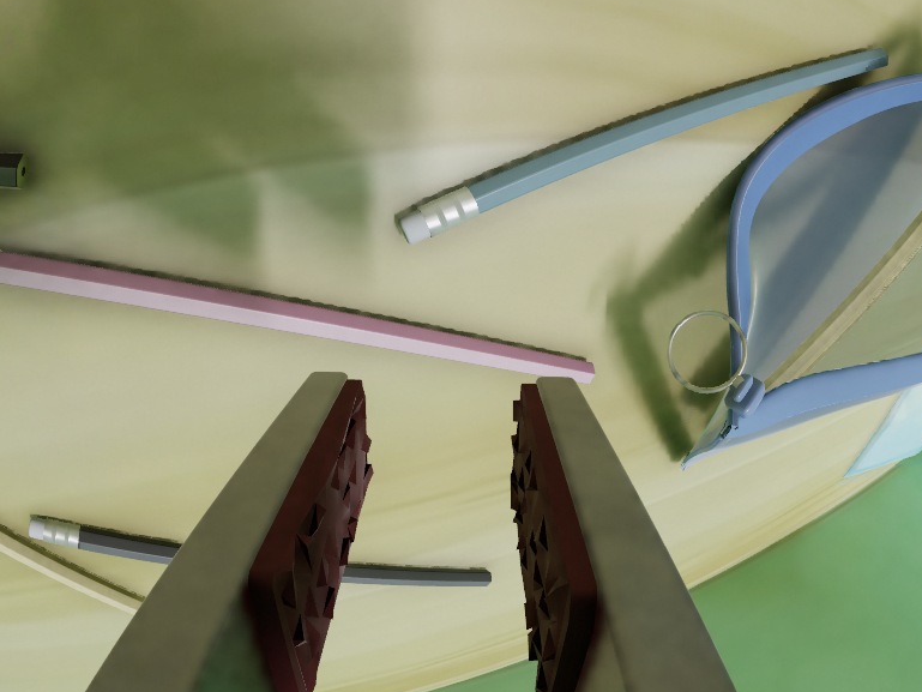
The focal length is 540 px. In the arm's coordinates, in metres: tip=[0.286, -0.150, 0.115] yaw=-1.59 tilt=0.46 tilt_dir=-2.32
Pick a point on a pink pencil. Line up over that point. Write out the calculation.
Pink pencil: at (73, 277)
Going straight down, the gripper lands at: (355, 244)
Gap right in the image ≈ -0.066 m
Gap up in the image ≈ 0.009 m (as if seen from straight overhead; perspective puts the point's pixel below the landing spot)
Image right, in the arm's axes = (cos(yaw), sin(yaw)) = (cos(-1.59), sin(-1.59)) = (-0.019, -1.000)
Image up, in the arm's axes = (-sin(yaw), cos(yaw)) = (1.000, -0.019)
Move = gap right × image right + gap up × image up = -0.066 × (-0.019, -1.000) + 0.009 × (1.000, -0.019) = (0.010, 0.066) m
Target = tip + move = (0.286, -0.150) + (0.010, 0.066) = (0.296, -0.084) m
Distance to move = √(0.010² + 0.066²) = 0.067 m
Lined up before moving (within 0.02 m)? 0.067 ≥ 0.02, so no
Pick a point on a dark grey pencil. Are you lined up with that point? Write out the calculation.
Dark grey pencil: at (91, 536)
Going straight down, the gripper lands at: (355, 244)
Gap right in the image ≈ -0.101 m
Gap up in the image ≈ -0.078 m
Image right, in the arm's axes = (cos(yaw), sin(yaw)) = (cos(-1.59), sin(-1.59)) = (-0.019, -1.000)
Image up, in the arm's axes = (-sin(yaw), cos(yaw)) = (1.000, -0.019)
Move = gap right × image right + gap up × image up = -0.101 × (-0.019, -1.000) + (-0.078) × (1.000, -0.019) = (-0.076, 0.102) m
Target = tip + move = (0.286, -0.150) + (-0.076, 0.102) = (0.210, -0.048) m
Distance to move = √((-0.076)² + 0.102²) = 0.127 m
Lined up (within 0.02 m)? 0.127 ≥ 0.02, so no
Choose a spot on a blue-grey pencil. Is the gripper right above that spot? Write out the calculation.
Blue-grey pencil: at (530, 180)
Going straight down, the gripper lands at: (355, 244)
Gap right in the image ≈ 0.041 m
Gap up in the image ≈ 0.014 m
Image right, in the arm's axes = (cos(yaw), sin(yaw)) = (cos(-1.59), sin(-1.59)) = (-0.019, -1.000)
Image up, in the arm's axes = (-sin(yaw), cos(yaw)) = (1.000, -0.019)
Move = gap right × image right + gap up × image up = 0.041 × (-0.019, -1.000) + 0.014 × (1.000, -0.019) = (0.013, -0.041) m
Target = tip + move = (0.286, -0.150) + (0.013, -0.041) = (0.299, -0.191) m
Distance to move = √(0.013² + (-0.041)²) = 0.043 m
Lined up (within 0.02 m)? 0.043 ≥ 0.02, so no
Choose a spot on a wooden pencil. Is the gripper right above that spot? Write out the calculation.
Wooden pencil: at (813, 348)
Going straight down, the gripper lands at: (355, 244)
Gap right in the image ≈ 0.151 m
Gap up in the image ≈ -0.041 m
Image right, in the arm's axes = (cos(yaw), sin(yaw)) = (cos(-1.59), sin(-1.59)) = (-0.019, -1.000)
Image up, in the arm's axes = (-sin(yaw), cos(yaw)) = (1.000, -0.019)
Move = gap right × image right + gap up × image up = 0.151 × (-0.019, -1.000) + (-0.041) × (1.000, -0.019) = (-0.044, -0.150) m
Target = tip + move = (0.286, -0.150) + (-0.044, -0.150) = (0.242, -0.300) m
Distance to move = √((-0.044)² + (-0.150)²) = 0.156 m
Lined up (within 0.02 m)? 0.156 ≥ 0.02, so no
